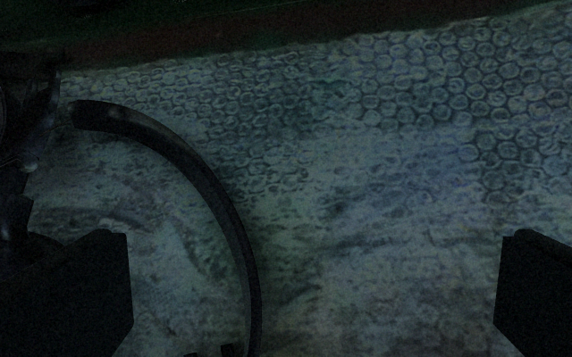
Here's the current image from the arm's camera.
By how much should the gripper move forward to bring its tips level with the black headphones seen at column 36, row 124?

Approx. 13.8 cm.

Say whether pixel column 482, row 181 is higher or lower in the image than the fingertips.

Higher.

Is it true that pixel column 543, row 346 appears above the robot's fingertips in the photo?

No.

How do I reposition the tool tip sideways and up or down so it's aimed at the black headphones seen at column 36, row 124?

Left: 15.1 cm, up: 2.8 cm.

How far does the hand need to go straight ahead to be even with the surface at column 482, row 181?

Approx. 10.9 cm.

